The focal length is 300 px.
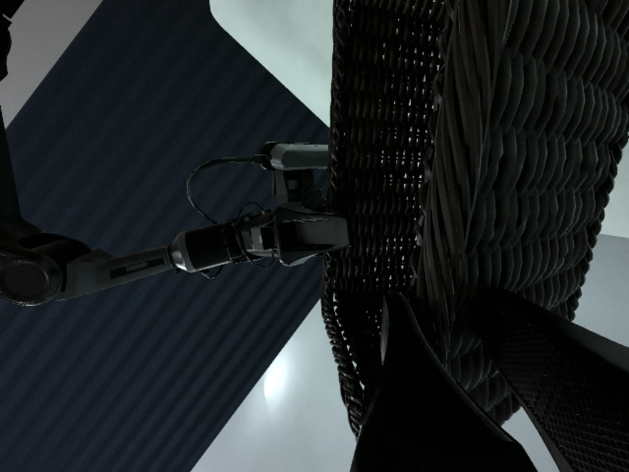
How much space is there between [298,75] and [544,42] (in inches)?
21.24

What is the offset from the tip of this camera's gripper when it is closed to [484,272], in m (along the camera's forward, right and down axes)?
(-0.007, 0.012, -0.015)

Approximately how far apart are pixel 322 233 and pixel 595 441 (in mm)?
185

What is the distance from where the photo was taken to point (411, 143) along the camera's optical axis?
0.796 feet

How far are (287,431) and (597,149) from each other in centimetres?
74.9

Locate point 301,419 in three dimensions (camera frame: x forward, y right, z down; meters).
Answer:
(0.662, -0.029, 0.403)

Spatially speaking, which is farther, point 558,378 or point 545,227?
point 545,227

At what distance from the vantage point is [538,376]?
0.281 feet

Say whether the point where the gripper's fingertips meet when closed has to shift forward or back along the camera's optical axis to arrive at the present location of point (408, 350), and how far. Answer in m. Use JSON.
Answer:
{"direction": "back", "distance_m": 0.040}

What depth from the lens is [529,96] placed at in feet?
0.298

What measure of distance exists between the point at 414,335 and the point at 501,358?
4.6 cm

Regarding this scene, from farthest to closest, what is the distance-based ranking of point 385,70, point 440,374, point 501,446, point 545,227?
point 385,70, point 545,227, point 440,374, point 501,446

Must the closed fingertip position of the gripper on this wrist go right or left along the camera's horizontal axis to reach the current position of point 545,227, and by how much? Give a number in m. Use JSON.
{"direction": "right", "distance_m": 0.041}

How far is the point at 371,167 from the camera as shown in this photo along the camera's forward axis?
0.254m

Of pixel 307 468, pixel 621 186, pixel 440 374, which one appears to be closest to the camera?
pixel 440 374

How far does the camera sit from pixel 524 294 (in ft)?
0.396

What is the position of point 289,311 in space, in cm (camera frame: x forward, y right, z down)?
(159.7, -13.3, 39.9)

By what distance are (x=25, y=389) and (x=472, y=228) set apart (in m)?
1.912

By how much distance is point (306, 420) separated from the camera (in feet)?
2.122

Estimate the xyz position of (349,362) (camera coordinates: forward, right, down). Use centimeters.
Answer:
(20.9, 2.4, 8.8)

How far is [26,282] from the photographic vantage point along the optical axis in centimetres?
33.3

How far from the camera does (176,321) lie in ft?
4.758

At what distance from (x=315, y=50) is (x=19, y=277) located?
18.61 inches

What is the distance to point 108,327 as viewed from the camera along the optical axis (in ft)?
4.525

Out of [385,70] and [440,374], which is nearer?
[440,374]

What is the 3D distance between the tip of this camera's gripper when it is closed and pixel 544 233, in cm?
5.1
